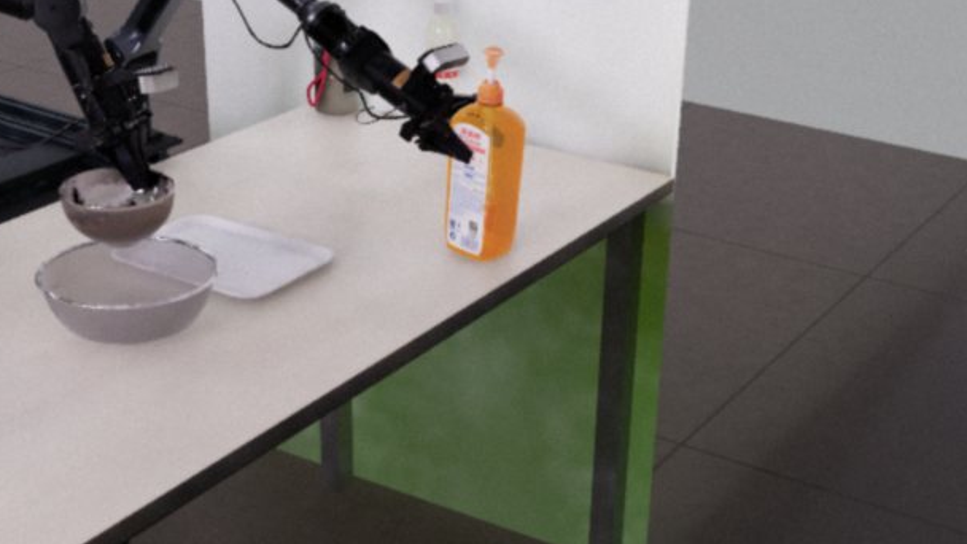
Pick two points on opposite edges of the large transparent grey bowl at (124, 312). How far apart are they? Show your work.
Actual size ≈ 19.7 cm
Endpoints: (44, 298), (213, 284)
Size in pixels = sqrt((213 - 44)^2 + (298 - 284)^2) = 170 px
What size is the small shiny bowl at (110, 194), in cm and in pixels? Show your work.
Actual size ≈ 12.7 cm
Endpoints: (62, 207), (172, 207)
Size in pixels = 172 - 62 = 110 px
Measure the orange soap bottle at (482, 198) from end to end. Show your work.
Actual size ≈ 21.8 cm
Endpoints: (479, 260), (489, 103)
Size in pixels = sqrt((489 - 479)^2 + (260 - 103)^2) = 157 px
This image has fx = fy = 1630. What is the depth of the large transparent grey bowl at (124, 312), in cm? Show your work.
Distance from the camera = focal length * actual size / size in pixels = 1630 * 19.7 / 170 = 188.9 cm
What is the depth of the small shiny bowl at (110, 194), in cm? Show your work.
Distance from the camera = focal length * actual size / size in pixels = 1630 * 12.7 / 110 = 188.2 cm
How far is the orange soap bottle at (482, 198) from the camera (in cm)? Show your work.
Distance from the camera = focal length * actual size / size in pixels = 1630 * 21.8 / 157 = 226.3 cm
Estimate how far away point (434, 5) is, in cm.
264.3
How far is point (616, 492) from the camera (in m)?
2.792
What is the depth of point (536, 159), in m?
2.635
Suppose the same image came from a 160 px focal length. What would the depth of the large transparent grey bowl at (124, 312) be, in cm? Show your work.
Distance from the camera = focal length * actual size / size in pixels = 160 * 19.7 / 170 = 18.5 cm
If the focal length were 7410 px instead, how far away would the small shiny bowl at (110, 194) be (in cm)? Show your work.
Distance from the camera = focal length * actual size / size in pixels = 7410 * 12.7 / 110 = 855.5 cm
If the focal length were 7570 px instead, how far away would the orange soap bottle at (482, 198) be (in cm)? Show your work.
Distance from the camera = focal length * actual size / size in pixels = 7570 * 21.8 / 157 = 1051.1 cm
